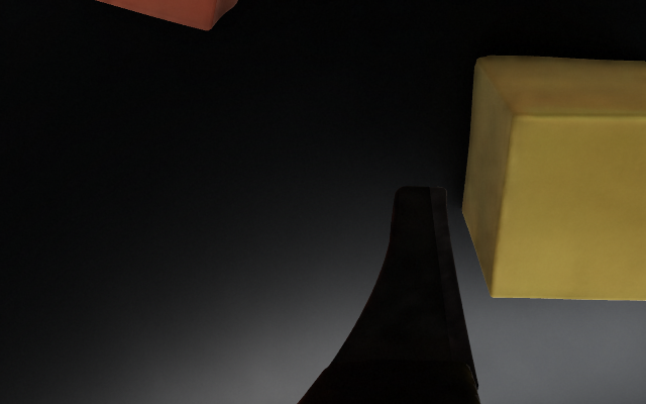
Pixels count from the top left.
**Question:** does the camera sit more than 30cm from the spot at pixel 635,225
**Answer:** No

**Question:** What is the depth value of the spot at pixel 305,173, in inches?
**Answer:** 6.3in

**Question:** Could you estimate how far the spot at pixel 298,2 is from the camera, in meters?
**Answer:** 0.145m

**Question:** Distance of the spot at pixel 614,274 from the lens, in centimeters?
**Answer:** 12.8cm

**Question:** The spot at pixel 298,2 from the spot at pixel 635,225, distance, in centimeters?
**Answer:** 7.4cm

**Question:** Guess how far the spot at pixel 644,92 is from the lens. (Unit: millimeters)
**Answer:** 126mm

